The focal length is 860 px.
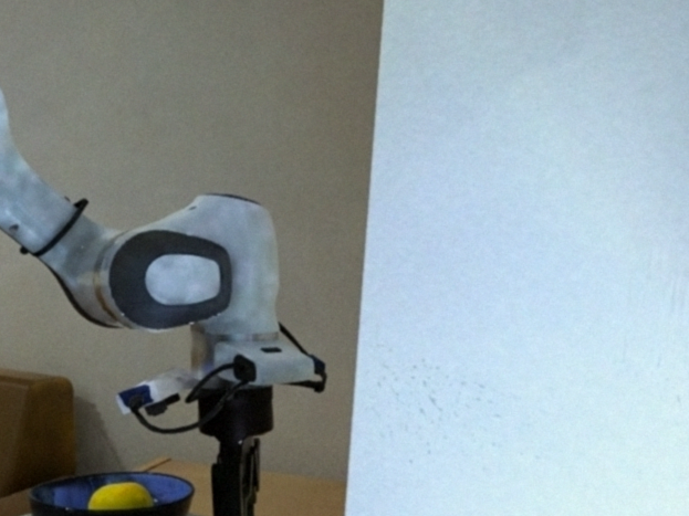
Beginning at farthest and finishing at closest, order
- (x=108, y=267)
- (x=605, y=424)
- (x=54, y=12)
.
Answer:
(x=54, y=12) > (x=108, y=267) > (x=605, y=424)

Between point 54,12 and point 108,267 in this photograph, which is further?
point 54,12

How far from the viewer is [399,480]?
0.555m

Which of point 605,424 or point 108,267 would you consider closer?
point 605,424

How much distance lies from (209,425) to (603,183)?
18.08 inches

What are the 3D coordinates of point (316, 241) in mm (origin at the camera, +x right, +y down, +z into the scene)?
(-45, -24, 1412)

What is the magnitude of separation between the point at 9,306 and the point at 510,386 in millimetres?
1228

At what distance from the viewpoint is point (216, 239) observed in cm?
80.2

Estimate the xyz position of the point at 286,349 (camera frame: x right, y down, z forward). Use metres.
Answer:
(-0.055, 0.089, 0.823)

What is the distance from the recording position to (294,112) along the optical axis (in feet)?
4.678

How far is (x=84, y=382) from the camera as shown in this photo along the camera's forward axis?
4.942ft

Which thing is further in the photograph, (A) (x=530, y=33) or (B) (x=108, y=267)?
(B) (x=108, y=267)

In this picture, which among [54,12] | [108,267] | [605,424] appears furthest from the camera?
[54,12]

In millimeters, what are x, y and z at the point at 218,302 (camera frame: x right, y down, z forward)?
(-115, 42, 786)

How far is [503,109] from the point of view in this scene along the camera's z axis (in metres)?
0.546

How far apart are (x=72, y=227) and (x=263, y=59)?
67.9cm

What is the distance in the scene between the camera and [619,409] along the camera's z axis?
0.524m

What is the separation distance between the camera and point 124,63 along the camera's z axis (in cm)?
149.9

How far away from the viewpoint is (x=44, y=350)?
1.526 meters

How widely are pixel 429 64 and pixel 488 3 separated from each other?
50 millimetres

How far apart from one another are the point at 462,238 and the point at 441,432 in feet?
0.413

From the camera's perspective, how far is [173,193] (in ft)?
4.834

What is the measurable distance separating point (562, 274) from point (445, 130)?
0.116m
